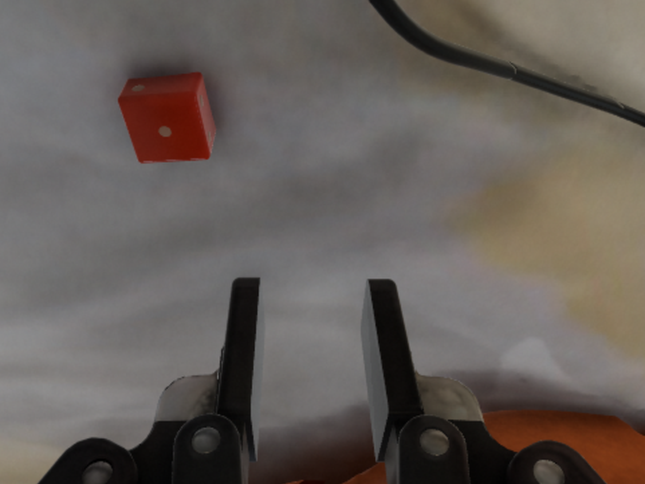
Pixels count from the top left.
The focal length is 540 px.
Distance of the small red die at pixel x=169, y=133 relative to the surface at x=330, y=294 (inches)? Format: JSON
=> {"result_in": 3.4}
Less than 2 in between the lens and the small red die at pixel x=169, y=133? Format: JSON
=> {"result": false}
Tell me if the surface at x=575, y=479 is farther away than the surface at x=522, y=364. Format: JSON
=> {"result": false}
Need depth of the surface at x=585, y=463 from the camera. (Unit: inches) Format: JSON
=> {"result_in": 3.7}
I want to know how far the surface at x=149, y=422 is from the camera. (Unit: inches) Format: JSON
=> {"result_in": 9.1}
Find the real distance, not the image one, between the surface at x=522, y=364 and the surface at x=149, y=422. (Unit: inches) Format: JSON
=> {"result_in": 6.2}
